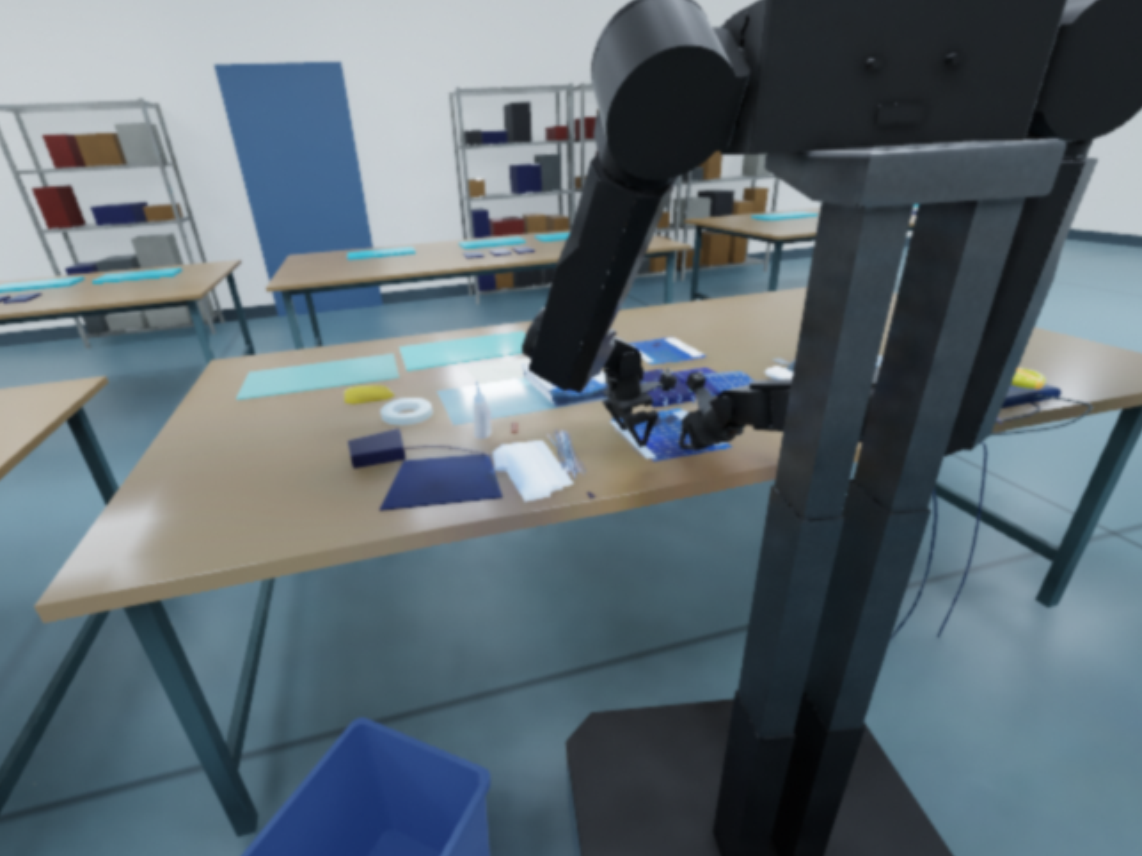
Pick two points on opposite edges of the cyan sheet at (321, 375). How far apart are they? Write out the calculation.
Actual size ≈ 42.7 cm
Opposite edges: (241, 386), (395, 365)
Apparent size = √((395 − 241)² + (386 − 365)²) = 155 px
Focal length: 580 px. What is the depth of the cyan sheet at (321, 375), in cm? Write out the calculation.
Distance from the camera = focal length × actual size / apparent size = 580 × 42.7 / 155 = 159.8 cm
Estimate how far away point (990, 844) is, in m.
1.183
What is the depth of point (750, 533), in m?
2.155
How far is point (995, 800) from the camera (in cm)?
126.0
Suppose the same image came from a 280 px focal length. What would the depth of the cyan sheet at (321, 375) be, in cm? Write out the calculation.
Distance from the camera = focal length × actual size / apparent size = 280 × 42.7 / 155 = 77.1 cm
